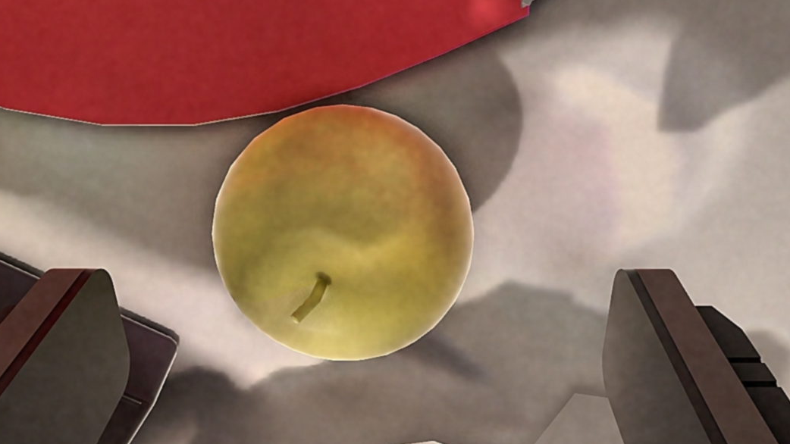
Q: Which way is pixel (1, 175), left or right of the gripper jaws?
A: Pretty sure it's left.
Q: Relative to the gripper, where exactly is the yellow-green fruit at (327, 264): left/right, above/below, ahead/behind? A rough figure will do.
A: Go 1 cm to the left, 0 cm up and 1 cm forward.
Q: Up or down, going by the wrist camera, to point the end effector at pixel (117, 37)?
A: Up from the camera's view.
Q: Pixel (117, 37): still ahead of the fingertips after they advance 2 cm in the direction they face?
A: yes
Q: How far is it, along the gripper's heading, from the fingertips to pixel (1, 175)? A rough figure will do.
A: I'd say 5 cm.
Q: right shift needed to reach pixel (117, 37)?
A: no
